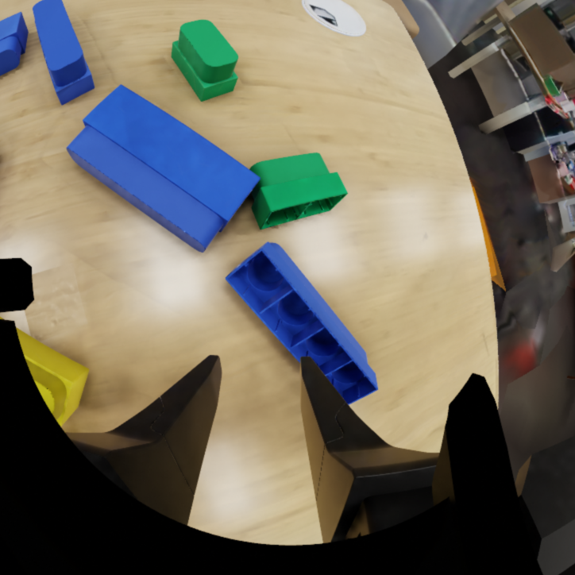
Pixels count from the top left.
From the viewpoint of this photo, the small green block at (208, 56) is 0.166 metres away.
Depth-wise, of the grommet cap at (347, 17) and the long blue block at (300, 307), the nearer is the long blue block.
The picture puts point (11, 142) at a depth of 0.143 metres.
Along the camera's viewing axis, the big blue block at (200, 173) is 0.171 metres out.
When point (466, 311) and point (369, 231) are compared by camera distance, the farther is point (466, 311).
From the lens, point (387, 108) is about 0.277 metres away.
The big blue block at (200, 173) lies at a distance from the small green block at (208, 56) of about 0.097 metres.
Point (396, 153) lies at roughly 0.275 metres from the camera.
